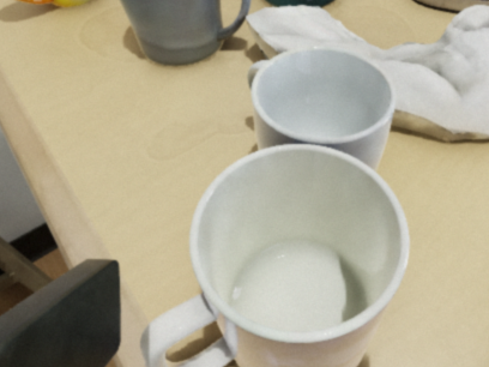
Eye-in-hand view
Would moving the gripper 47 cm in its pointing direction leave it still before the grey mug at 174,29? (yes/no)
No
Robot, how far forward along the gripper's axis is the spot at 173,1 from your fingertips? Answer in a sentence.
Ignoring sideways offset, the spot at 173,1 is ahead of the fingertips along the gripper's axis by 0.204 m.
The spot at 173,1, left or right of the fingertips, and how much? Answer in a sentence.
Compared with the fingertips, the spot at 173,1 sits off to the side by 0.099 m left.
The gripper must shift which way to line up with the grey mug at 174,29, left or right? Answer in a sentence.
To center on the grey mug at 174,29, the arm must translate left.
